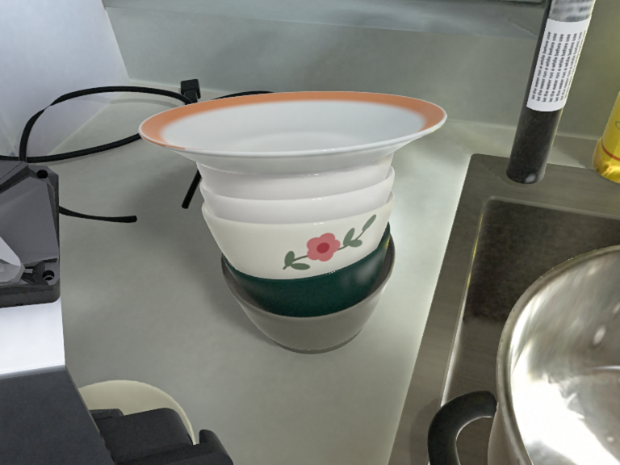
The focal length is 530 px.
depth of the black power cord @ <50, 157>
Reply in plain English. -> In camera coordinates, the black power cord @ <50, 157> has a depth of 23.2 inches.
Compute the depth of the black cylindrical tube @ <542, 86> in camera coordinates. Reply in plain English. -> The black cylindrical tube @ <542, 86> is at a depth of 17.5 inches.
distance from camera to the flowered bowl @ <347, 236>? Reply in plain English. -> The flowered bowl @ <347, 236> lies at roughly 12.4 inches from the camera.
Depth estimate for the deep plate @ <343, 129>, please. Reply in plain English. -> The deep plate @ <343, 129> lies at roughly 15.7 inches from the camera.
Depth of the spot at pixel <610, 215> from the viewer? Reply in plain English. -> Seen from the camera, the spot at pixel <610, 215> lies at a depth of 19.1 inches.
